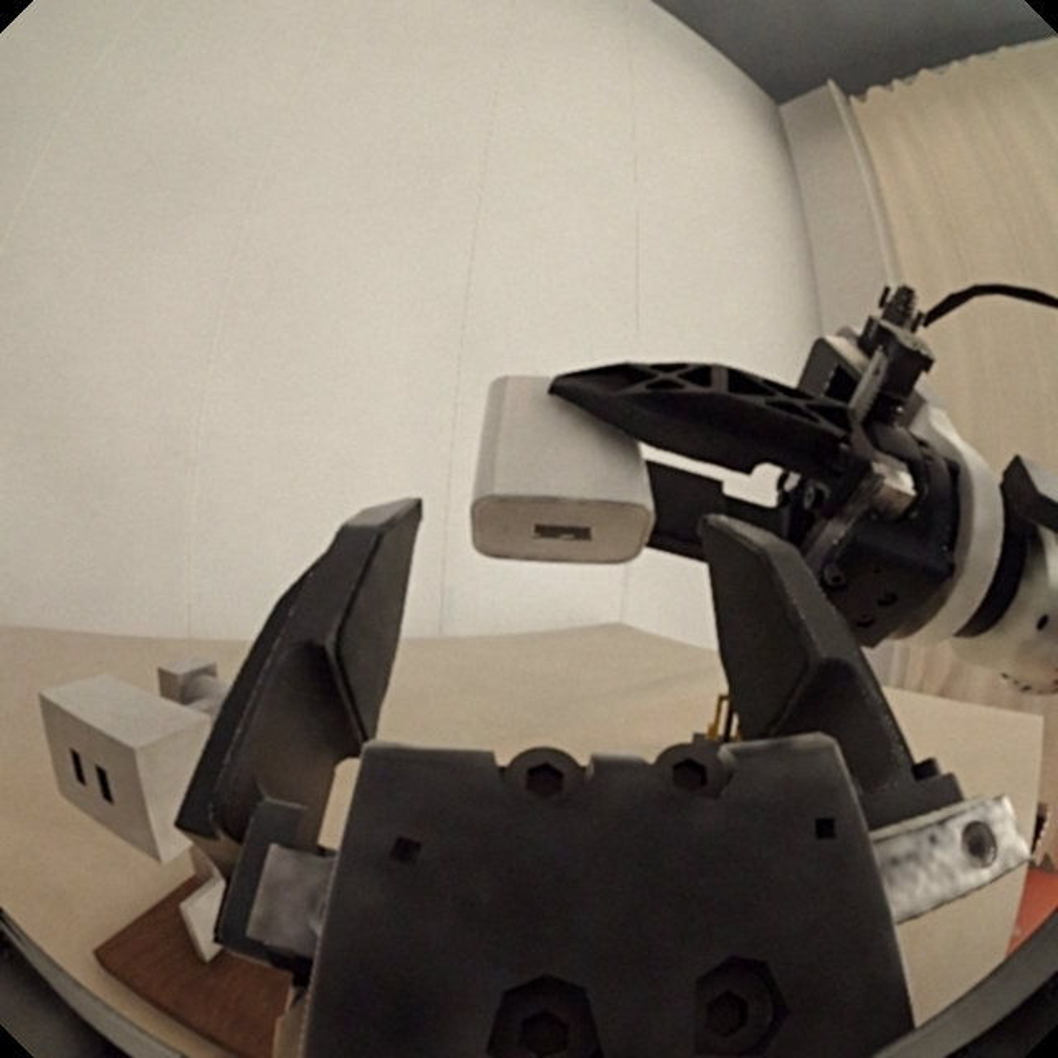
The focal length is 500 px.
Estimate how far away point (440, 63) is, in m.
0.760
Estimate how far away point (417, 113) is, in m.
0.750
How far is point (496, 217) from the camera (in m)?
0.859
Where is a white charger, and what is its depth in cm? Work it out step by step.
Location: (559, 473)
Endpoints: (476, 463), (646, 475)
Apparent size = √((646 - 476)² + (475 - 463)²) = 170 px
Actual size ≈ 3.7 cm
Depth = focal length × actual size / apparent size = 500 × 3.7 / 170 = 10.9 cm
